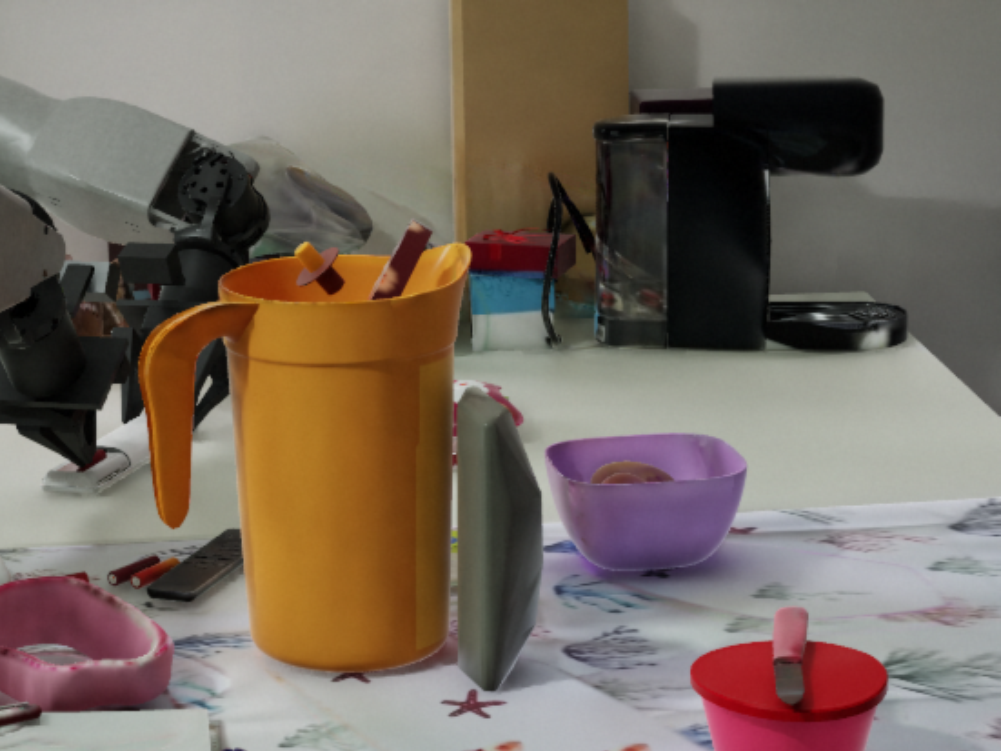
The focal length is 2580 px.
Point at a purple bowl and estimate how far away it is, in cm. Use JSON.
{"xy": [711, 488], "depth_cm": 165.7}
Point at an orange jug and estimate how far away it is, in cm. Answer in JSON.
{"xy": [327, 515], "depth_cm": 148.1}
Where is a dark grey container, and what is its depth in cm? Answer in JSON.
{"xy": [493, 455], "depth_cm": 145.1}
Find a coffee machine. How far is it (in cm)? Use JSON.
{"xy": [700, 317], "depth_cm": 233.0}
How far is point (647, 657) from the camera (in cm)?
153.2
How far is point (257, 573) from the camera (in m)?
1.52
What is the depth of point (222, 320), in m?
1.47
